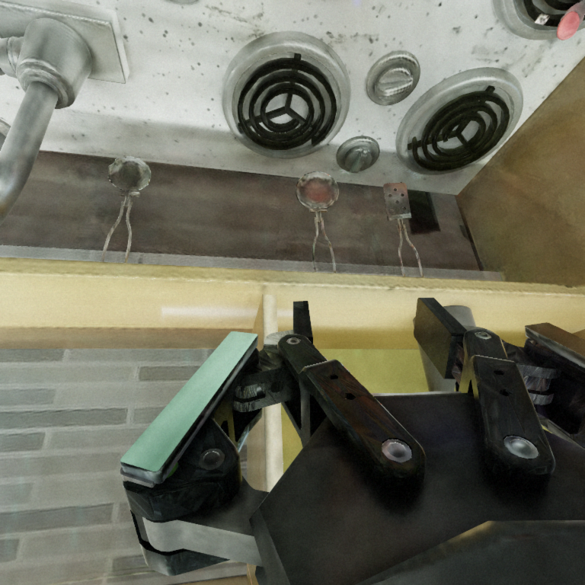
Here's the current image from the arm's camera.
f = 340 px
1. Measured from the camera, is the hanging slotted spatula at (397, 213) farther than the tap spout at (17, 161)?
Yes.
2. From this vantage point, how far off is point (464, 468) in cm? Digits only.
7.1
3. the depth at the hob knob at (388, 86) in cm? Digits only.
32.9
